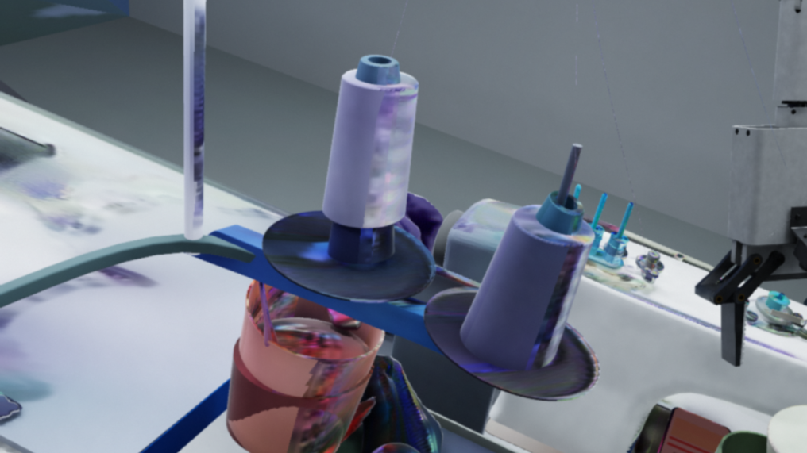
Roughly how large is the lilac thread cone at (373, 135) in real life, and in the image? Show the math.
Physical size ≈ 15.3 cm
Endpoints: (356, 264), (385, 56)
Size in the image = √((385 − 356)² + (264 − 56)²) = 210 px
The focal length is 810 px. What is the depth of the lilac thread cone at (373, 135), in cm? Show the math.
Depth = focal length × physical size / size in the image = 810 × 15.3 / 210 = 59.0 cm
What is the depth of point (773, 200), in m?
0.64
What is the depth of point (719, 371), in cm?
83.6
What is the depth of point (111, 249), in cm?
62.6
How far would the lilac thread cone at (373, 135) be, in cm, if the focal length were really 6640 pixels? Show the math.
Depth = focal length × physical size / size in the image = 6640 × 15.3 / 210 = 483.8 cm
